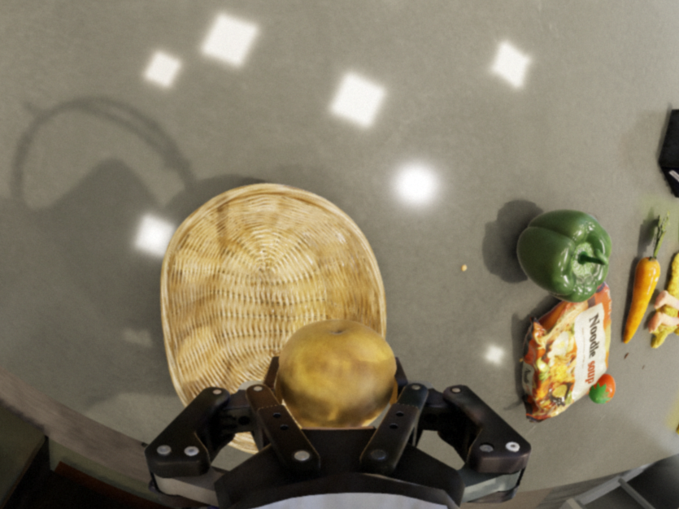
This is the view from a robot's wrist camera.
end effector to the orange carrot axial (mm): 140
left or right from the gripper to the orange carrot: right
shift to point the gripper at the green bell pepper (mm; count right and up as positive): (210, 51)
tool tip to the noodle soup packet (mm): 281
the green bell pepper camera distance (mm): 248
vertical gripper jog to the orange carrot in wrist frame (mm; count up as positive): 6
